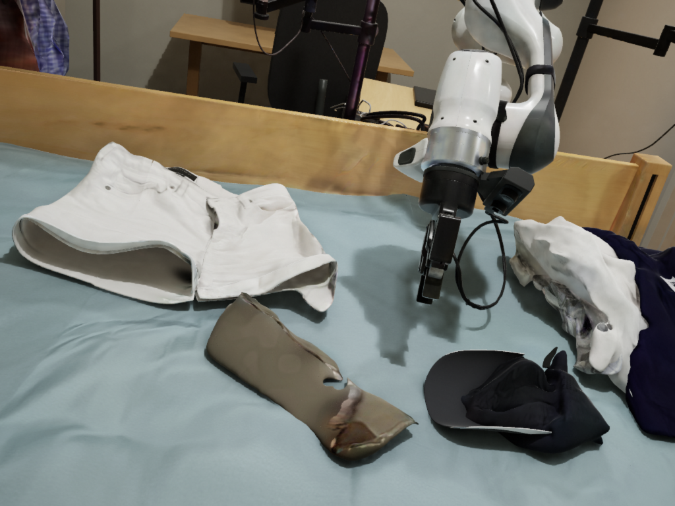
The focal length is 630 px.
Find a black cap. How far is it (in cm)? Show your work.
Location: (534, 394)
Endpoints: (425, 404), (589, 399)
Span in pixels = √((589 − 425)² + (404 − 399)²) = 164 px
Real span ≈ 19.9 cm
Distance = focal length × real span / span in pixels = 630 × 19.9 / 164 = 76.4 cm
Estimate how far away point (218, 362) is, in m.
0.798
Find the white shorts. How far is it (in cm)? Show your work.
Location: (122, 205)
Endpoints: (53, 202), (337, 274)
Span in pixels = √((337 − 53)² + (274 − 202)²) = 293 px
Real span ≈ 46.9 cm
Distance = focal length × real span / span in pixels = 630 × 46.9 / 293 = 100.8 cm
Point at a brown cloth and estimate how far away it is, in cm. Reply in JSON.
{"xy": [293, 362], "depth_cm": 79.7}
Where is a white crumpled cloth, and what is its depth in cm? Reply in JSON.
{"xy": [614, 276], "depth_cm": 92.2}
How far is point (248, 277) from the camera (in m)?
0.946
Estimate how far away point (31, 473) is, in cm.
59.3
